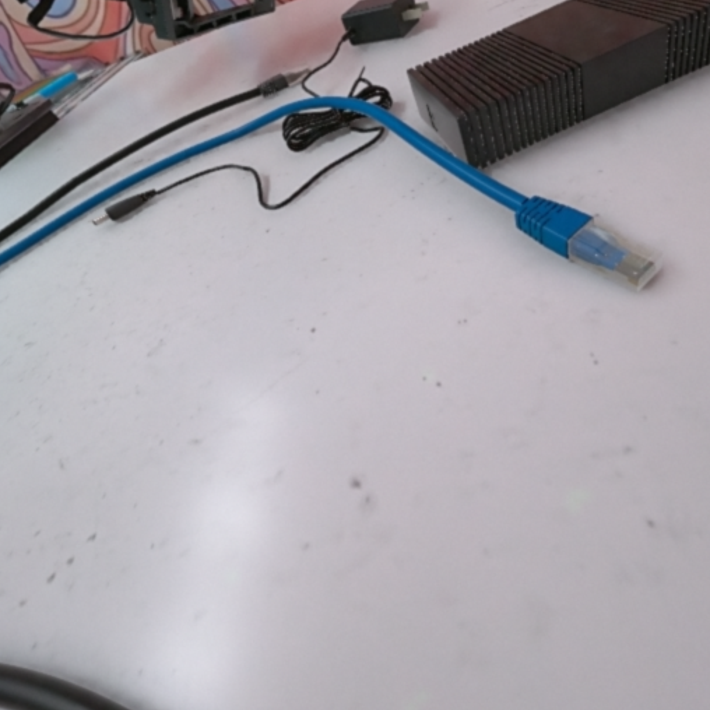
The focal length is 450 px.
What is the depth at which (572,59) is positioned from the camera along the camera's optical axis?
13.8 centimetres

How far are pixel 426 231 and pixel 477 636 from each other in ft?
0.376

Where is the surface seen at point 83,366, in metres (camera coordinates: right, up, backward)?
(-0.104, 0.003, -0.192)

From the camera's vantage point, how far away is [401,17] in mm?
269

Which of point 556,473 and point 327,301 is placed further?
point 327,301

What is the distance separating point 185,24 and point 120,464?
0.989ft

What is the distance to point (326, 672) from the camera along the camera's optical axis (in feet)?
0.346

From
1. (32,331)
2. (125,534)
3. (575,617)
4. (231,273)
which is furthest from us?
(32,331)

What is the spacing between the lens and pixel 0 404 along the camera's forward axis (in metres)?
0.199

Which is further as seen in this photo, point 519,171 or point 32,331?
point 32,331

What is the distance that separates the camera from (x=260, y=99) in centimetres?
30.5

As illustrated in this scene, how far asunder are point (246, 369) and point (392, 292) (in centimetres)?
5.4

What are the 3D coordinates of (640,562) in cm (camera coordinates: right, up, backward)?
(5.4, -3.4, -9.1)

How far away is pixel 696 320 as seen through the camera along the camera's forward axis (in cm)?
10.4

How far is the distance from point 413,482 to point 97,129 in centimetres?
47.1

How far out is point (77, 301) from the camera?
0.225 m

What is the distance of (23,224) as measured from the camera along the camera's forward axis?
0.309 m

